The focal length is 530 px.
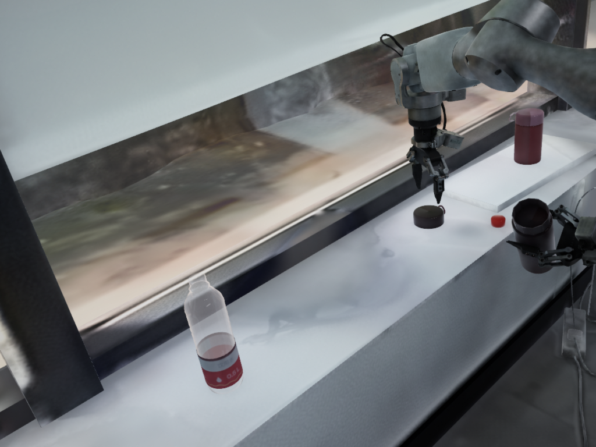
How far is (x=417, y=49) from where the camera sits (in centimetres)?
99.0

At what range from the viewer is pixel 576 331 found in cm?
134.8

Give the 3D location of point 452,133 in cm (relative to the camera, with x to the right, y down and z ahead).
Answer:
(33.9, -19.7, 117.0)

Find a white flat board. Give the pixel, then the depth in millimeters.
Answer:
[482,183], 1350 millimeters

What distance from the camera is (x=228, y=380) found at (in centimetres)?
84.9

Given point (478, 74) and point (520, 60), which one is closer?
point (520, 60)

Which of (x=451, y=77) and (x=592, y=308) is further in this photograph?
(x=592, y=308)

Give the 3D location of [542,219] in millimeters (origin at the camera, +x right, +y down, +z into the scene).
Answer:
(451, -8, 982)

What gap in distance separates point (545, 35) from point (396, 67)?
15.50 inches

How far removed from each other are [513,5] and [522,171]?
74.6 centimetres

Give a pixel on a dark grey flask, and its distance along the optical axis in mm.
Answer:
(533, 222), 986 mm

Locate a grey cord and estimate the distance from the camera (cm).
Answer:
(579, 369), 129.1 cm

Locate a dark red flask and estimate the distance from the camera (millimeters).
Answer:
[532,141], 1371 millimeters

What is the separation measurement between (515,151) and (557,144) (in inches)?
6.83

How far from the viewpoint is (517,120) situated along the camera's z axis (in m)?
1.37

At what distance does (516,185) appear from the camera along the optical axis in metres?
1.31

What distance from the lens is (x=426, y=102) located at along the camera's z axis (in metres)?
1.09

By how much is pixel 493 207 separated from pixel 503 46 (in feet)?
2.01

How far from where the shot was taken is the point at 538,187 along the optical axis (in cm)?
131.9

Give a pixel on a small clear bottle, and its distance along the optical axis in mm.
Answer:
[220, 339], 815 mm

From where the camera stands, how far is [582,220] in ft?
3.05
